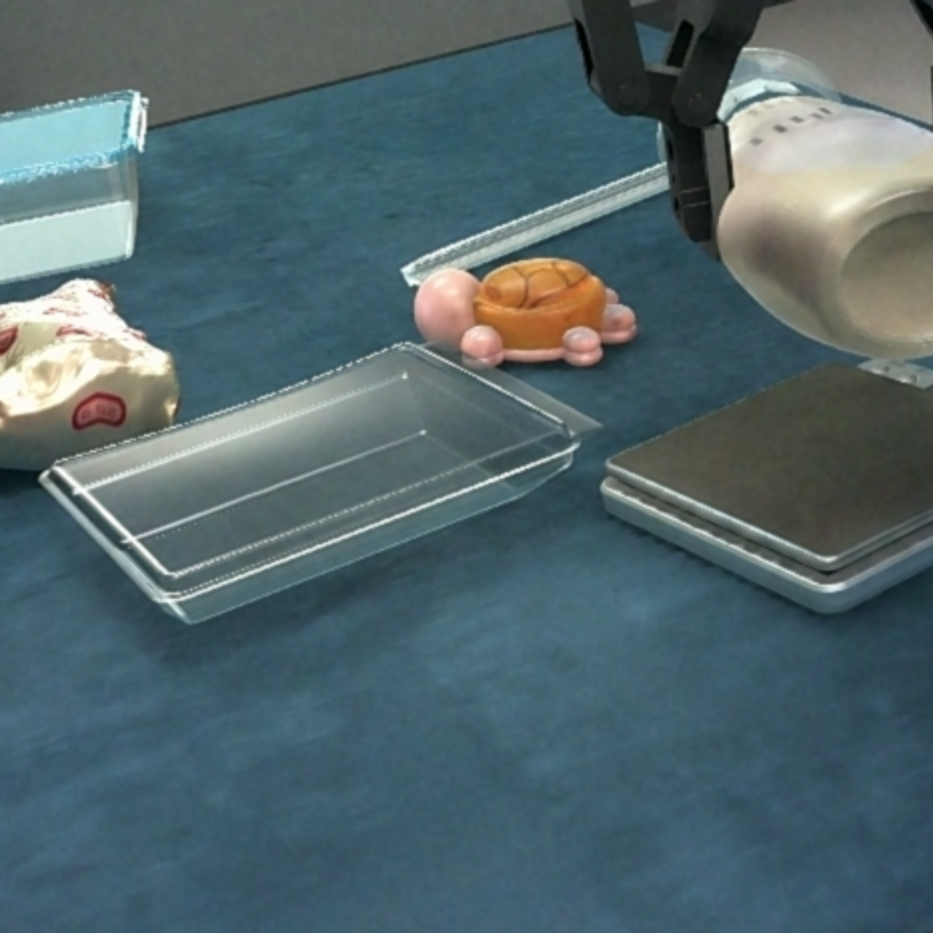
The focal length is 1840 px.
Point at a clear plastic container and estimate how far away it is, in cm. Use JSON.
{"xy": [315, 485], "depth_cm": 54.7}
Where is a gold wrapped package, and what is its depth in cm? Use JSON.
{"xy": [3, 397], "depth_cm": 63.7}
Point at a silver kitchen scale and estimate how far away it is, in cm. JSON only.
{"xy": [799, 493], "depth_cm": 52.0}
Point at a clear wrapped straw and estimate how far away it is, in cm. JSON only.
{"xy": [463, 253], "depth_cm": 79.3}
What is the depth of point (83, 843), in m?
0.45
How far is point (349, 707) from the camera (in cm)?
49.1
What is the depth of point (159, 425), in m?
0.66
